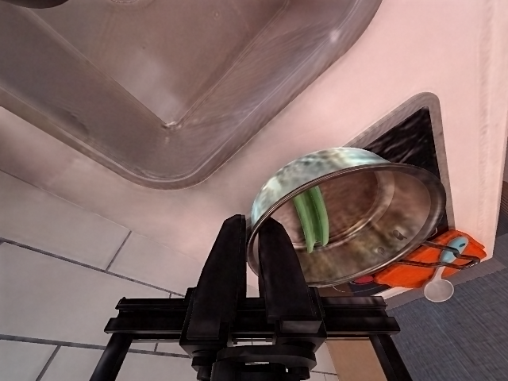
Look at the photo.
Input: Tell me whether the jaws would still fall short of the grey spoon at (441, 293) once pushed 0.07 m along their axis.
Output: No
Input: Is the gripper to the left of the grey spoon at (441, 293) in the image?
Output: Yes
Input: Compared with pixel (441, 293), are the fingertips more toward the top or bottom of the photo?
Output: Top
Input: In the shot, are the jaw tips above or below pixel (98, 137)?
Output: Below
